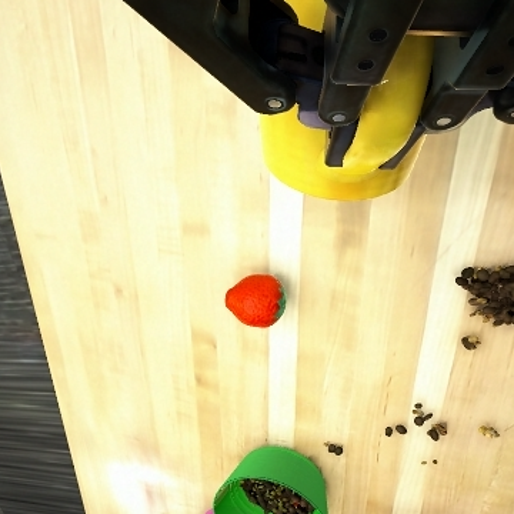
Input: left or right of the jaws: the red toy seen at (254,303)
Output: left
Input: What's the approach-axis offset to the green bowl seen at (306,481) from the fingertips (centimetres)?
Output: 26.8cm
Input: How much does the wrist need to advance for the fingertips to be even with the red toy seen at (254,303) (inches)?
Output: 6.6in
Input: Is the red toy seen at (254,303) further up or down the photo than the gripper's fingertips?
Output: down
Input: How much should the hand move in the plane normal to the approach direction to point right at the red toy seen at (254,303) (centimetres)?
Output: 4.8cm left and 5.1cm down
